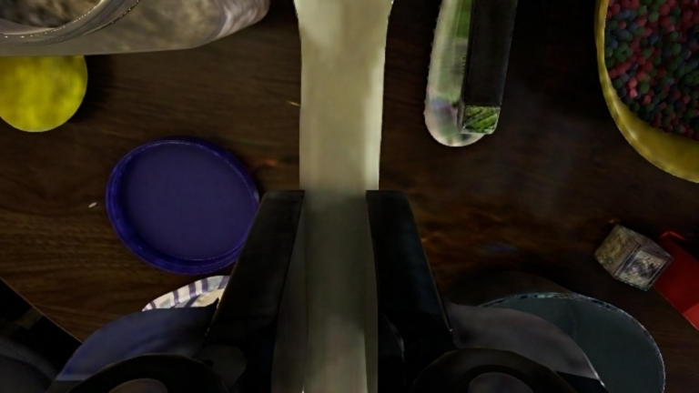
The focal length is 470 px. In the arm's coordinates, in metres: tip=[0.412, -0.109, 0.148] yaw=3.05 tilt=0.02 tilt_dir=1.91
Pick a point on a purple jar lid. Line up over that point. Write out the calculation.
Purple jar lid: at (189, 223)
Going straight down, the gripper lands at: (342, 58)
Gap right in the image ≈ -0.104 m
Gap up in the image ≈ -0.106 m
Image right, in the arm's axes = (cos(yaw), sin(yaw)) = (cos(3.05), sin(3.05)) = (-0.996, 0.091)
Image up, in the arm's axes = (-sin(yaw), cos(yaw)) = (-0.091, -0.996)
Move = gap right × image right + gap up × image up = -0.104 × (-0.996, 0.091) + (-0.106) × (-0.091, -0.996) = (0.113, 0.096) m
Target = tip + move = (0.412, -0.109) + (0.113, 0.096) = (0.525, -0.013) m
Distance to move = √(0.113² + 0.096²) = 0.148 m
Lined up before moving (within 0.02 m)? 0.148 ≥ 0.02, so no
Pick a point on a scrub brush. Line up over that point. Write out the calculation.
Scrub brush: at (461, 95)
Going straight down, the gripper lands at: (342, 58)
Gap right in the image ≈ 0.058 m
Gap up in the image ≈ -0.010 m
Image right, in the arm's axes = (cos(yaw), sin(yaw)) = (cos(3.05), sin(3.05)) = (-0.996, 0.091)
Image up, in the arm's axes = (-sin(yaw), cos(yaw)) = (-0.091, -0.996)
Move = gap right × image right + gap up × image up = 0.058 × (-0.996, 0.091) + (-0.010) × (-0.091, -0.996) = (-0.057, 0.015) m
Target = tip + move = (0.412, -0.109) + (-0.057, 0.015) = (0.355, -0.094) m
Distance to move = √((-0.057)² + 0.015²) = 0.059 m
Lined up before moving (within 0.02 m)? 0.059 ≥ 0.02, so no
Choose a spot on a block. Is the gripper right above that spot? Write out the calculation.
Block: at (618, 255)
Going straight down, the gripper lands at: (342, 58)
Gap right in the image ≈ 0.180 m
Gap up in the image ≈ -0.123 m
Image right, in the arm's axes = (cos(yaw), sin(yaw)) = (cos(3.05), sin(3.05)) = (-0.996, 0.091)
Image up, in the arm's axes = (-sin(yaw), cos(yaw)) = (-0.091, -0.996)
Move = gap right × image right + gap up × image up = 0.180 × (-0.996, 0.091) + (-0.123) × (-0.091, -0.996) = (-0.168, 0.139) m
Target = tip + move = (0.412, -0.109) + (-0.168, 0.139) = (0.244, 0.030) m
Distance to move = √((-0.168)² + 0.139²) = 0.218 m
Lined up (within 0.02 m)? 0.218 ≥ 0.02, so no
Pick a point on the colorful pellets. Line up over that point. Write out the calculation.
Colorful pellets: at (642, 78)
Going straight down, the gripper lands at: (342, 58)
Gap right in the image ≈ 0.156 m
Gap up in the image ≈ -0.006 m
Image right, in the arm's axes = (cos(yaw), sin(yaw)) = (cos(3.05), sin(3.05)) = (-0.996, 0.091)
Image up, in the arm's axes = (-sin(yaw), cos(yaw)) = (-0.091, -0.996)
Move = gap right × image right + gap up × image up = 0.156 × (-0.996, 0.091) + (-0.006) × (-0.091, -0.996) = (-0.155, 0.020) m
Target = tip + move = (0.412, -0.109) + (-0.155, 0.020) = (0.257, -0.089) m
Distance to move = √((-0.155)² + 0.020²) = 0.156 m
Lined up before moving (within 0.02 m)? 0.156 ≥ 0.02, so no
